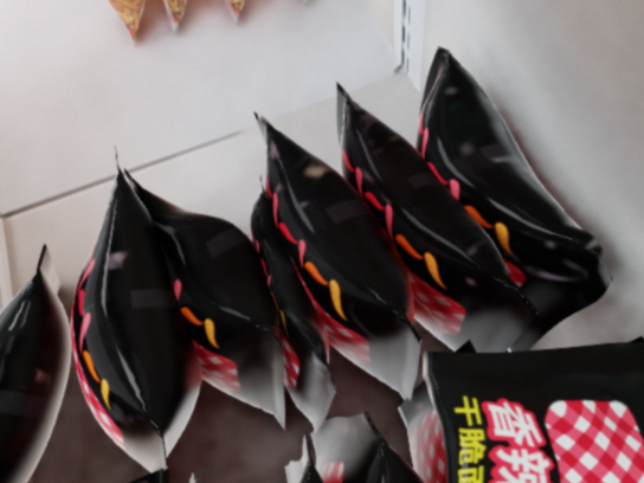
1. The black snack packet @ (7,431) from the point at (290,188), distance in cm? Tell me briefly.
Approximately 17 centimetres.
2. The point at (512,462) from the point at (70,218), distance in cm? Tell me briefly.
Approximately 36 centimetres.
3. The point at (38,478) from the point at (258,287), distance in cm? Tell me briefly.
Approximately 19 centimetres.
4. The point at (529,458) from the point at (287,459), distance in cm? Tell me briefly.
Approximately 17 centimetres.
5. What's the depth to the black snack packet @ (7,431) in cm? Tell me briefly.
I'd estimate 27 centimetres.
